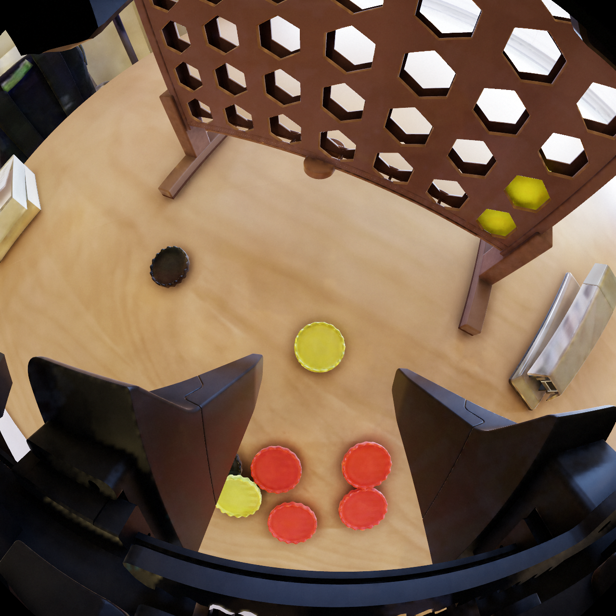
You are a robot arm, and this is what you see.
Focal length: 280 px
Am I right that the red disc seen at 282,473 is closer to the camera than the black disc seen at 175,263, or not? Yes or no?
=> yes
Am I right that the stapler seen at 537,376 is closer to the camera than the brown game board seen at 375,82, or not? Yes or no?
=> no
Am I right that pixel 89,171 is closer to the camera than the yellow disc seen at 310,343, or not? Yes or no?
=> no
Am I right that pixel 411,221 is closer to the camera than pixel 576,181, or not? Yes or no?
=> no
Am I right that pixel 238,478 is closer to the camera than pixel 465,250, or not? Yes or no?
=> yes
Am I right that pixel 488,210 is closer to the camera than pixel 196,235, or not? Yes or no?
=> yes
